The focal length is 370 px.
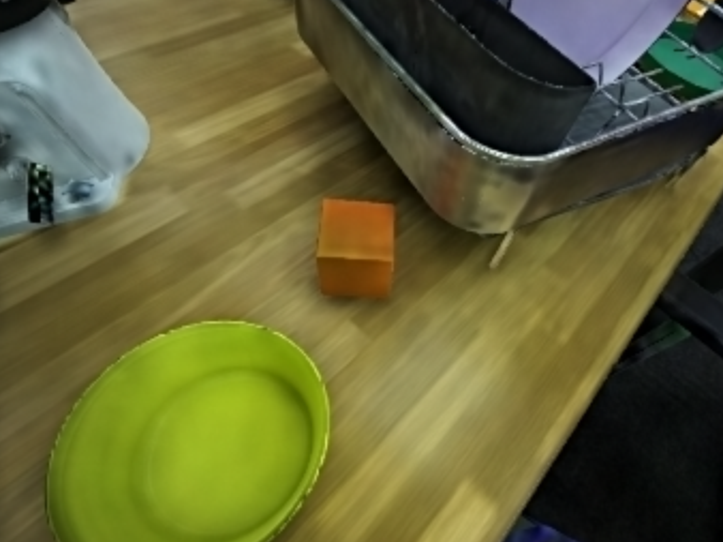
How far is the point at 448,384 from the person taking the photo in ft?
0.840

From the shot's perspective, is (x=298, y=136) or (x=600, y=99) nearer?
(x=298, y=136)

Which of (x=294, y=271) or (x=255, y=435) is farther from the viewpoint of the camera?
(x=294, y=271)

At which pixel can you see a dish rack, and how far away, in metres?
[644,146], 0.258 metres

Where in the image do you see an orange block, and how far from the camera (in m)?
[364,234], 0.265 m

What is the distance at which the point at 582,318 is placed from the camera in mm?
287

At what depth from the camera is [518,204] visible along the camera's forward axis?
0.237 metres

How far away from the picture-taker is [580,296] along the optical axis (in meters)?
0.298

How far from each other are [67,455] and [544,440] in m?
0.269

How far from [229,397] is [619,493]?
3.419 feet

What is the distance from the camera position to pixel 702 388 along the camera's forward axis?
3.135ft

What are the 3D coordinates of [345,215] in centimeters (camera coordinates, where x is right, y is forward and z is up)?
(-0.7, 27.4, 3.7)

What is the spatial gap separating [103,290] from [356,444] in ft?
0.694

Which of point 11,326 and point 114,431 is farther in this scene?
point 11,326

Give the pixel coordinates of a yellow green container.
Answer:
[167, 502]

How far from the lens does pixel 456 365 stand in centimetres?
26.4

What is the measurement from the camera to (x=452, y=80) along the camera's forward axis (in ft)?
0.738

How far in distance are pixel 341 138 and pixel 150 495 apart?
1.087 feet

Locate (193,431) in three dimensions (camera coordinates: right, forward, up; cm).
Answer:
(-10.0, 23.9, -10.1)

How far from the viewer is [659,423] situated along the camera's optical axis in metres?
0.902
